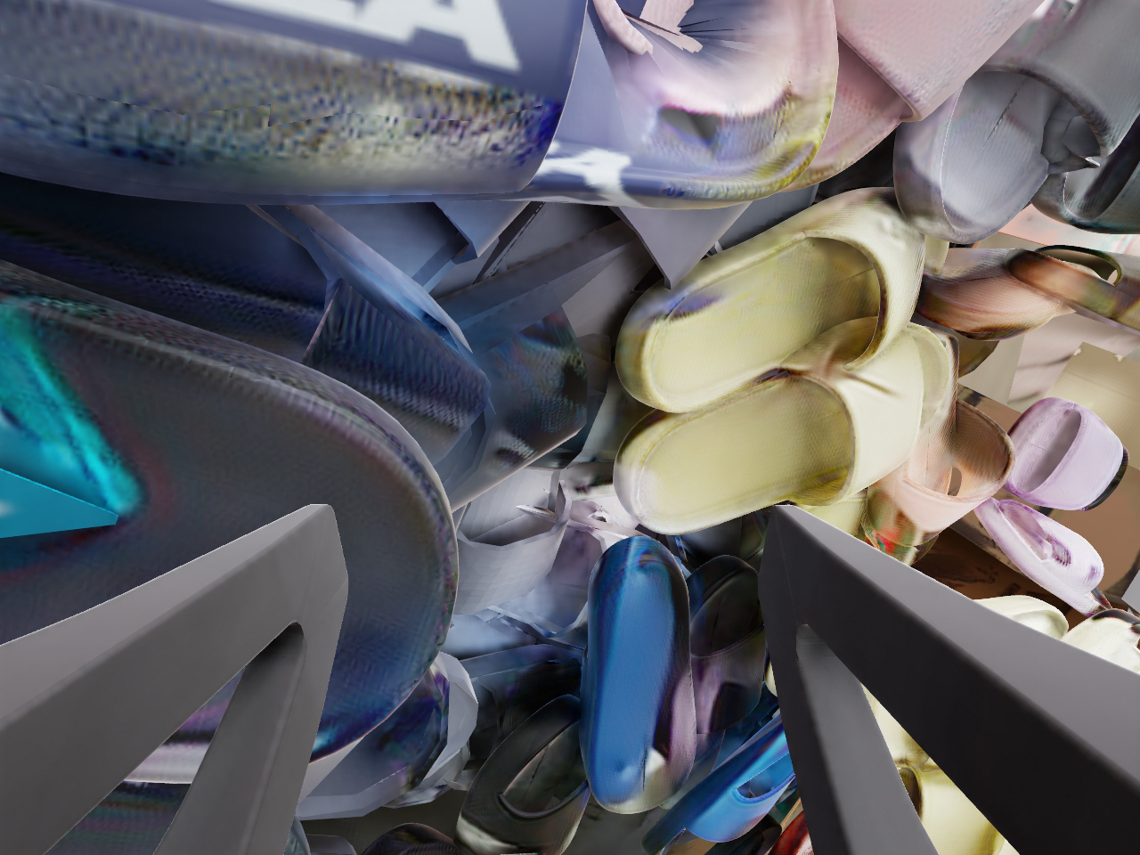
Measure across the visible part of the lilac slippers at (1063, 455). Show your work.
Physical span ≈ 9.4 cm
Opposite edges: (1039, 505), (1088, 408)
Apparent span = √((1088 - 1039)² + (505 - 408)²) = 109 px
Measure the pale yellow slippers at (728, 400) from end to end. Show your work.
Physical span ≈ 19.6 cm
Opposite edges: (616, 455), (913, 311)
Apparent span = √((913 - 616)² + (455 - 311)²) = 330 px
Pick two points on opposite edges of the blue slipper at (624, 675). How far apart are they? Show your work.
Physical span ≈ 7.4 cm
Opposite edges: (581, 675), (692, 675)
Apparent span = 692 - 581 = 111 px
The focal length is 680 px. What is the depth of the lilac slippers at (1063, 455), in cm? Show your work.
Distance from the camera = focal length × physical span / apparent span = 680 × 9.4 / 109 = 58.6 cm
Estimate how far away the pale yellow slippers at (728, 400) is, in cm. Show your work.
Distance from the camera = focal length × physical span / apparent span = 680 × 19.6 / 330 = 40.4 cm
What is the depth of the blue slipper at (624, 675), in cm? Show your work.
Distance from the camera = focal length × physical span / apparent span = 680 × 7.4 / 111 = 45.3 cm
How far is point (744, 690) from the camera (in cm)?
58.8
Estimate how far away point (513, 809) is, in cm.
44.8
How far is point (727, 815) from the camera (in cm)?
46.8
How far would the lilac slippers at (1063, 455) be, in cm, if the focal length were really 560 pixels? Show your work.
Distance from the camera = focal length × physical span / apparent span = 560 × 9.4 / 109 = 48.3 cm
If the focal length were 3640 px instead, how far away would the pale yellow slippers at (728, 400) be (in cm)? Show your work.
Distance from the camera = focal length × physical span / apparent span = 3640 × 19.6 / 330 = 216.2 cm
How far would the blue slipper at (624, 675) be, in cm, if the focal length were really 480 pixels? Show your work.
Distance from the camera = focal length × physical span / apparent span = 480 × 7.4 / 111 = 32.0 cm
